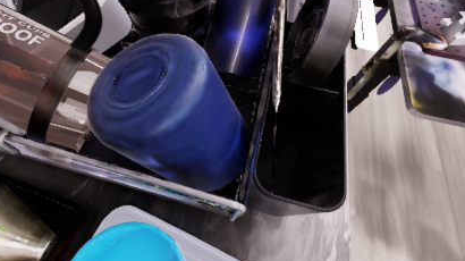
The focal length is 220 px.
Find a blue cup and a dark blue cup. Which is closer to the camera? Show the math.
Blue cup: at (159, 89), depth ≈ 12.3 cm
Dark blue cup: at (246, 30), depth ≈ 22.4 cm
Depths: 12.3 < 22.4
Answer: blue cup
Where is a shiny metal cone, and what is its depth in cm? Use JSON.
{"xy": [3, 238], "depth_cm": 21.1}
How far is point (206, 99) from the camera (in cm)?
12.9
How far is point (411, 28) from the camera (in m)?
0.44
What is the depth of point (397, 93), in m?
1.42
